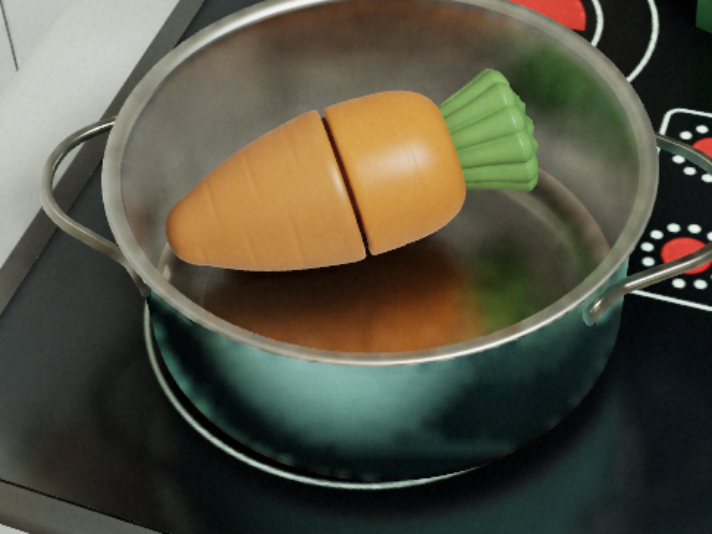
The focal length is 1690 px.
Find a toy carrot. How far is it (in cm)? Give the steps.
Location: (256, 189)
Edge pixels: (167, 241), (347, 181)
Apparent size = √((347 - 167)² + (241 - 181)²) = 190 px
Actual size ≈ 4.7 cm
Depth = focal length × actual size / apparent size = 1690 × 4.7 / 190 = 41.8 cm
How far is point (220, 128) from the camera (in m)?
0.429
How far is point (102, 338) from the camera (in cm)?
41.0
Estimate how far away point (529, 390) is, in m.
0.351
